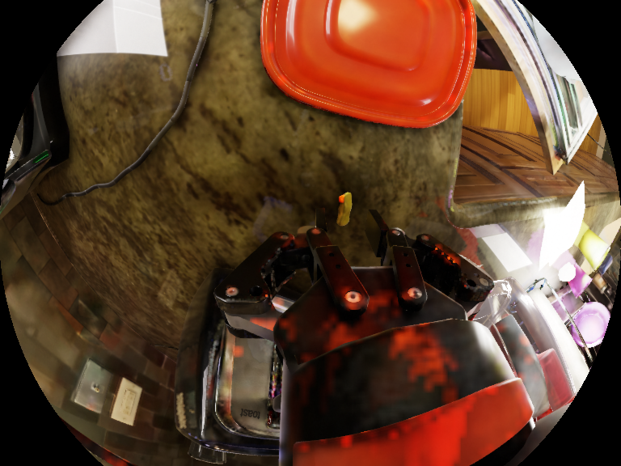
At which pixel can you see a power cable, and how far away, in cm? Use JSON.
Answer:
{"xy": [192, 67], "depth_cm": 10.5}

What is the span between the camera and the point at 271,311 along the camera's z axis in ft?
0.275

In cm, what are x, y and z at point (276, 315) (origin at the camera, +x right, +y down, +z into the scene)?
(-1.4, 3.3, 8.2)

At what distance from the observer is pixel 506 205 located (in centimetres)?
19.1

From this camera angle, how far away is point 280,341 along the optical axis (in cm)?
6.7

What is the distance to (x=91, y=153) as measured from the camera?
13.4 centimetres

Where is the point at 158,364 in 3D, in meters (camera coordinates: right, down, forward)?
(-0.441, 0.380, 0.428)

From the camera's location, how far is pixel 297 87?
12.3 centimetres

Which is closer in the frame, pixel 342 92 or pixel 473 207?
pixel 342 92

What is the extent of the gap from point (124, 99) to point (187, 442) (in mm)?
884

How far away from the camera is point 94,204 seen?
17.1 cm

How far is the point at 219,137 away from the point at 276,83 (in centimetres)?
6.1

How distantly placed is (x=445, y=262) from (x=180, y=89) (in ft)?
0.713

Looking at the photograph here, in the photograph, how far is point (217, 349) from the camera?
144 mm

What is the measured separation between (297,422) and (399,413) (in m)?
0.024

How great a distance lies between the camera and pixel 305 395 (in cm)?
4.0

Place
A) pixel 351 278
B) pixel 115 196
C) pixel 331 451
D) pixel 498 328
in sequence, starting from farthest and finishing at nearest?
1. pixel 498 328
2. pixel 115 196
3. pixel 351 278
4. pixel 331 451

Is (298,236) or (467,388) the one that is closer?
(467,388)
